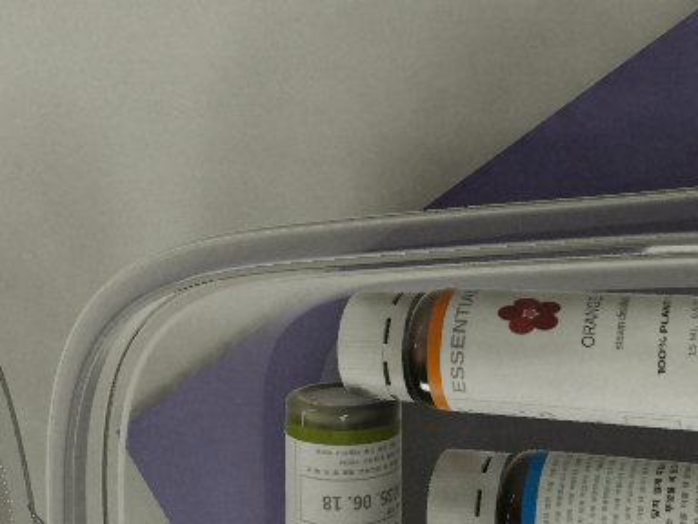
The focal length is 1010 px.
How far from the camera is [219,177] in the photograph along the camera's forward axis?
0.230m

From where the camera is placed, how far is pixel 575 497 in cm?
18.0

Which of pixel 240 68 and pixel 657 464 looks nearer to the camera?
pixel 657 464

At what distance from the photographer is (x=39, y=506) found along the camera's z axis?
0.261 m

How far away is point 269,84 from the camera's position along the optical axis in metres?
0.222

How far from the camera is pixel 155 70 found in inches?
9.18

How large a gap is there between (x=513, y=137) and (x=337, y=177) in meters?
0.040

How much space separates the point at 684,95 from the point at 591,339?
0.166ft

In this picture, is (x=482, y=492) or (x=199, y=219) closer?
(x=482, y=492)

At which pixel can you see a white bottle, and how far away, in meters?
(682, 373), 0.168 meters

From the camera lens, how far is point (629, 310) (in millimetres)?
175

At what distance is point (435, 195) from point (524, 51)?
0.034 metres

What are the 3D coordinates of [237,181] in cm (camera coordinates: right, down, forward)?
(-2.5, -1.8, 22.8)

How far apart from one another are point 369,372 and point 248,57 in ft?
0.255

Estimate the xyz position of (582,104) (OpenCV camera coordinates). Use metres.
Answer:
(0.045, -0.031, 0.194)

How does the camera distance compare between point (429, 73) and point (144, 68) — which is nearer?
point (429, 73)

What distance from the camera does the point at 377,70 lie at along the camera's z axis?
0.695 ft

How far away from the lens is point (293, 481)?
0.202 meters
